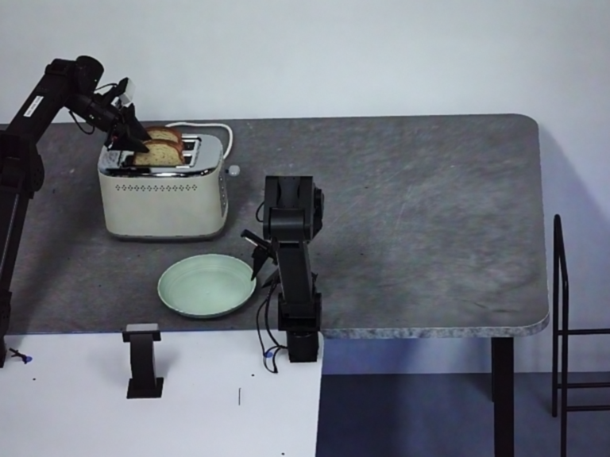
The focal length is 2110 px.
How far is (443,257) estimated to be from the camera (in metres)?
4.274

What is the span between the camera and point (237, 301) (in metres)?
4.186

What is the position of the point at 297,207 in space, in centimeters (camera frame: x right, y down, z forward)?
(-1.4, -3.8, 378.1)

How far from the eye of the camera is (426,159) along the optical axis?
179.94 inches

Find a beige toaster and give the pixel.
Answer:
(154, 207)

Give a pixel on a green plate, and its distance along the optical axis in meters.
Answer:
(218, 288), 4.225 meters

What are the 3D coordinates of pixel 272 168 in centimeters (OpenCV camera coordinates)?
(-7.0, -13.0, 457.7)

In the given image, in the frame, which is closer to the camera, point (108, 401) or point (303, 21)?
point (108, 401)

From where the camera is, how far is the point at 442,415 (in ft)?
16.475

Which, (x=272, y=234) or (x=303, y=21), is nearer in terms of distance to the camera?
(x=272, y=234)

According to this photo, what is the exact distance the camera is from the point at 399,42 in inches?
181.64

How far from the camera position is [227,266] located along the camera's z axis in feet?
14.016

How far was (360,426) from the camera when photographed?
5007mm

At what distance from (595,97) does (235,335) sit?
3.554ft

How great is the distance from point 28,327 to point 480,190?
100.3cm

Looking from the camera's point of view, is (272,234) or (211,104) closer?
(272,234)

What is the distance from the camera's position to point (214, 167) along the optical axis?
427.5 cm

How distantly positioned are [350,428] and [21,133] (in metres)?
1.353

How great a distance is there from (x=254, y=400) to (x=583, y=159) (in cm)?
120.4
